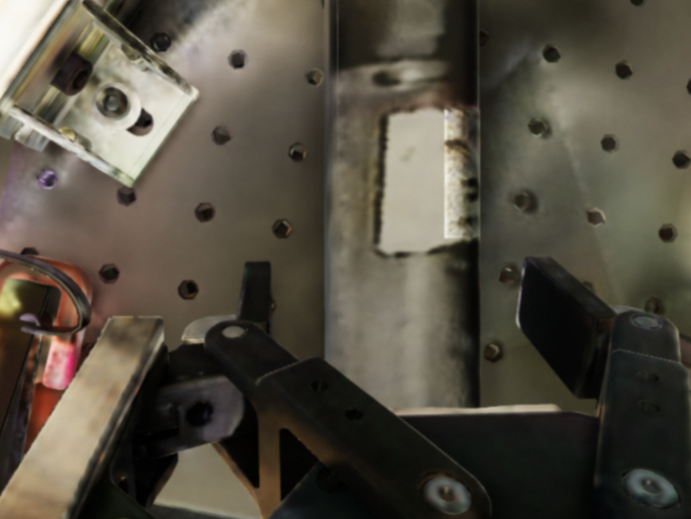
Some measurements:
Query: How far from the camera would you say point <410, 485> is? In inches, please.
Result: 3.0 inches
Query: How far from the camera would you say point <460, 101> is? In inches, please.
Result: 6.6 inches
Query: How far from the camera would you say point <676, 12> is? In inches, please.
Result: 8.0 inches
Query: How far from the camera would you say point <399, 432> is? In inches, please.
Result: 3.4 inches
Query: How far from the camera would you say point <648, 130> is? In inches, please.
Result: 8.0 inches
